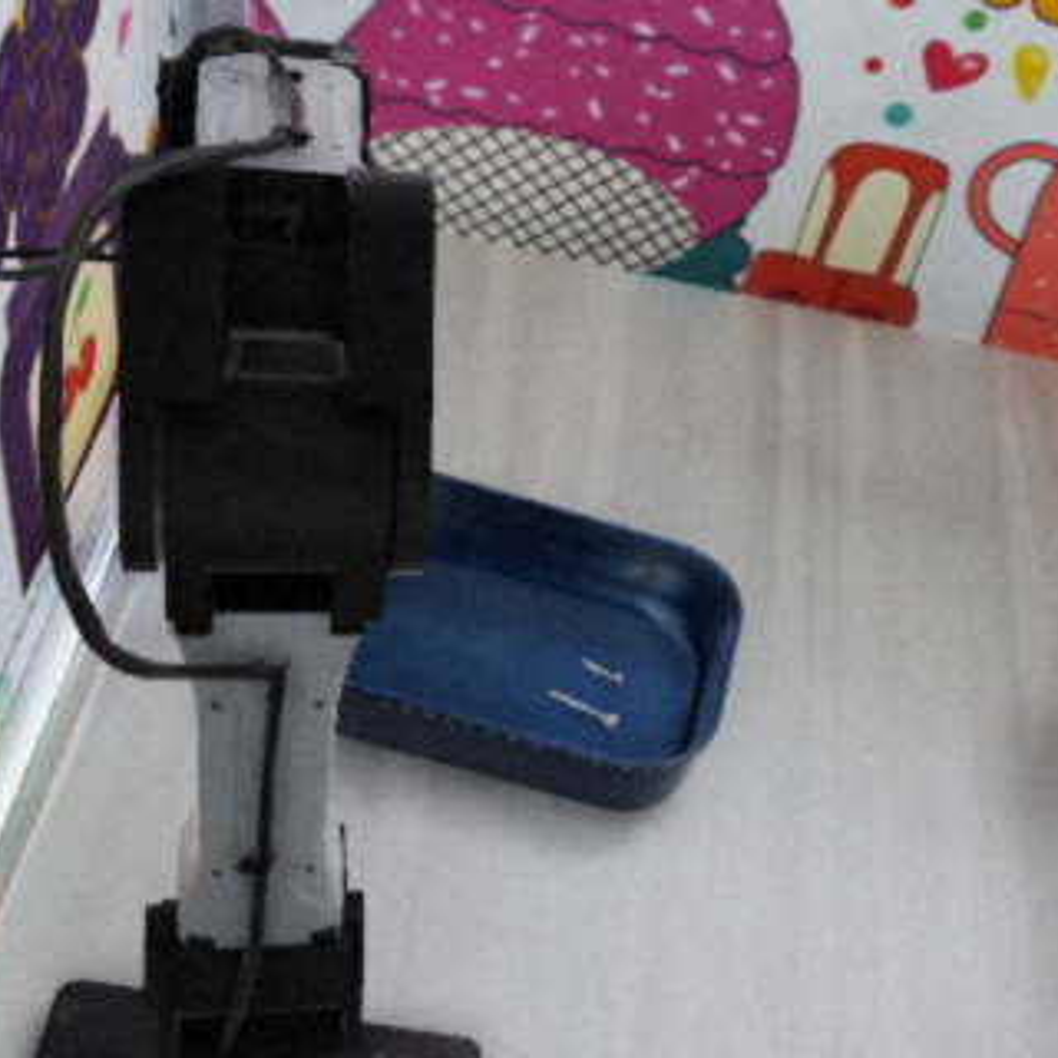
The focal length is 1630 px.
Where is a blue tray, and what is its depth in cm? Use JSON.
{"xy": [424, 672], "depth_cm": 94.2}
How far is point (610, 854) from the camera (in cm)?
89.4
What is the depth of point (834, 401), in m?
1.174
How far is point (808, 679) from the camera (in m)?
1.004
